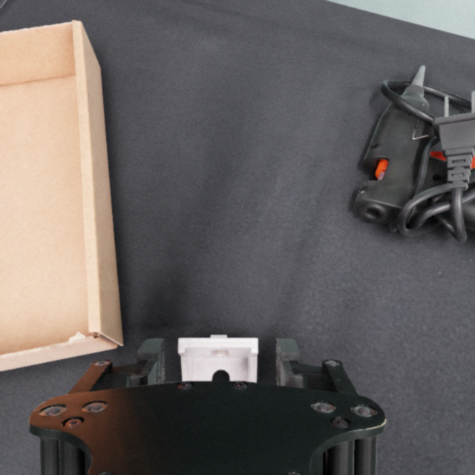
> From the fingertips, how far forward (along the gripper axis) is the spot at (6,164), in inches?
3.5
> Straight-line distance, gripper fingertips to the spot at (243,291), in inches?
2.3
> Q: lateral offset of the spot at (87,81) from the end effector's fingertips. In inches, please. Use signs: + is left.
+3.2
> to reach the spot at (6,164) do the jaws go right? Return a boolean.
false
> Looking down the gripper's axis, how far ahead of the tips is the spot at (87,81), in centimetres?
7.1
